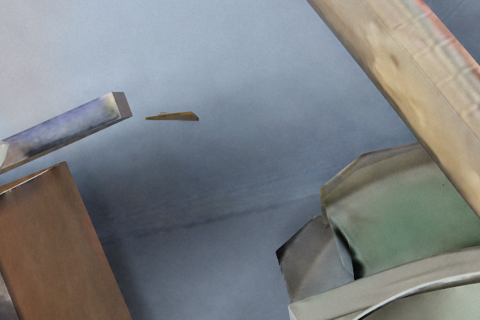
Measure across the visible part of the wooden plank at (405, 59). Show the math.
Real size ≈ 6.9 cm
Opposite edges: (374, 85), (446, 26)
Size in the image = √((446 − 374)² + (85 − 26)²) = 93 px
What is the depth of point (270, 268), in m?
0.923
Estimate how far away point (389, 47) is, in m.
0.668
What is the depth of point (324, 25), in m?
0.878
